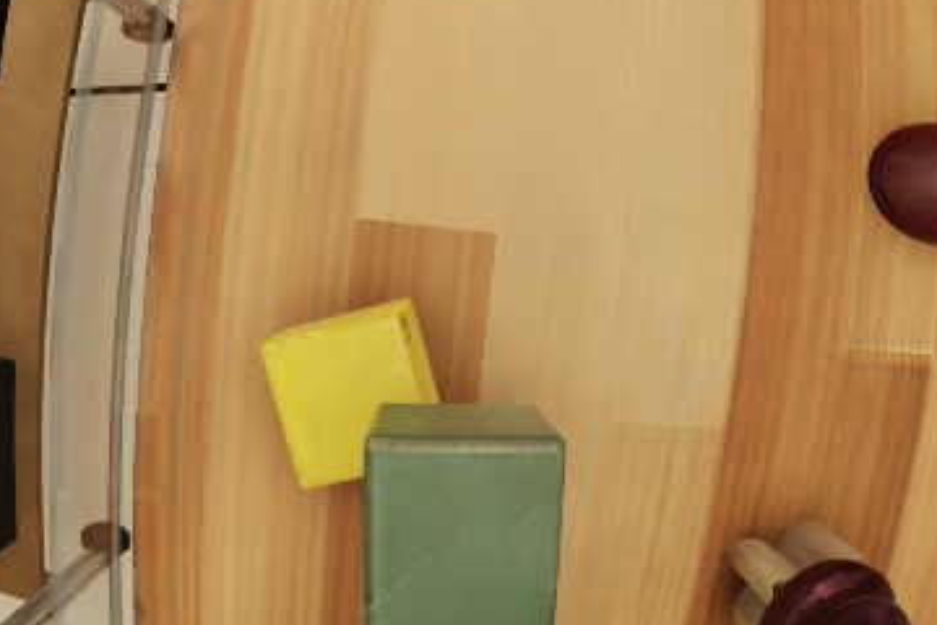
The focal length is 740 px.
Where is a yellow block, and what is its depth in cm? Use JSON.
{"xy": [318, 394], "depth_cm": 13.3}
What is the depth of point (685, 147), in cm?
16.2
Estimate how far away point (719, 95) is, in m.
0.162
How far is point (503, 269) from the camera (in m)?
0.162
